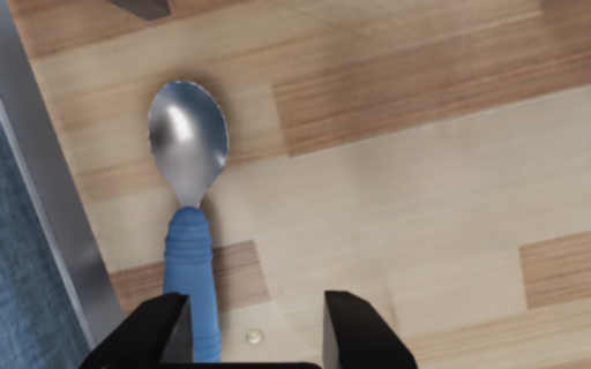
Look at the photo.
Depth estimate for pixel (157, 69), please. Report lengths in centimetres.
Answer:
16.4
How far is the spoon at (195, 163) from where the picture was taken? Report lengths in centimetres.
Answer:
16.9
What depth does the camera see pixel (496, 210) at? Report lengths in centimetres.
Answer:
17.6
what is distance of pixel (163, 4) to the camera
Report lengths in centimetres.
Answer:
15.1
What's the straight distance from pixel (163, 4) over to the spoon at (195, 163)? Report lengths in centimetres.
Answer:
5.9
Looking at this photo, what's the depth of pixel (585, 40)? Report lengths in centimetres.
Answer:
16.0
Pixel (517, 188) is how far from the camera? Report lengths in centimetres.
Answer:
17.4
